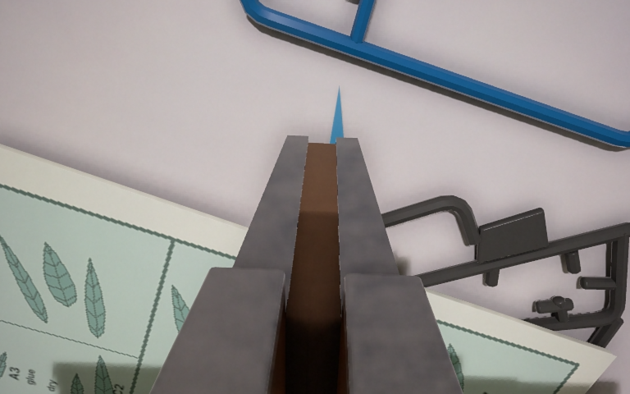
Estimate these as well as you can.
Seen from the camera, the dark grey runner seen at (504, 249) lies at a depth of 106 mm.
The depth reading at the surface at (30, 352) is 120 mm.
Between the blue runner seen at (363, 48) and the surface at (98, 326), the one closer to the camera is the blue runner seen at (363, 48).
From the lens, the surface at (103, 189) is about 99 mm away.
